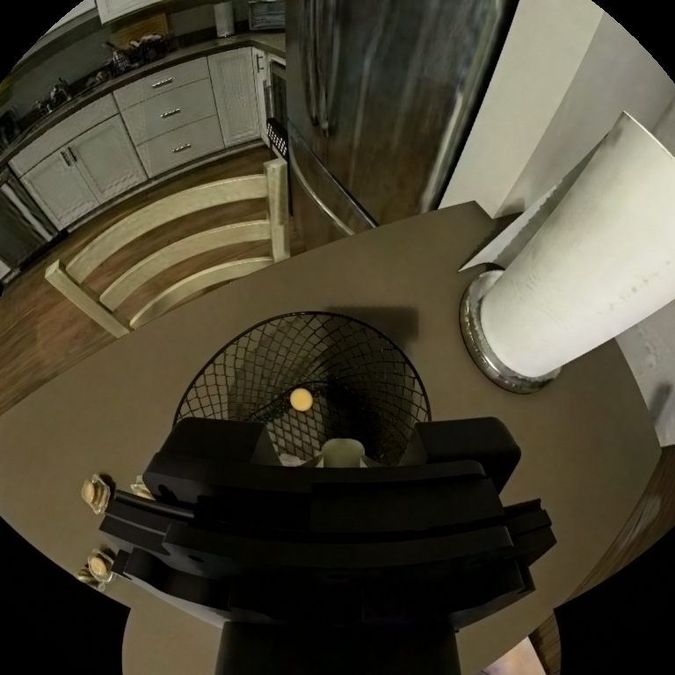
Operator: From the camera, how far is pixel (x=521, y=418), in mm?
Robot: 307 mm
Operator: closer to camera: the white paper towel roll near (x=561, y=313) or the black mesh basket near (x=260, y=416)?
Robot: the white paper towel roll
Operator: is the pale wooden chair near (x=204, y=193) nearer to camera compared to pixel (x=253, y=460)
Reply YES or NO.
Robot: NO
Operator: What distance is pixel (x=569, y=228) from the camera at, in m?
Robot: 0.170 m
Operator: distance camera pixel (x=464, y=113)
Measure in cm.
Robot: 35.4 cm
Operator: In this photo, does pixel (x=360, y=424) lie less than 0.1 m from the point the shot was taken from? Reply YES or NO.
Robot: NO
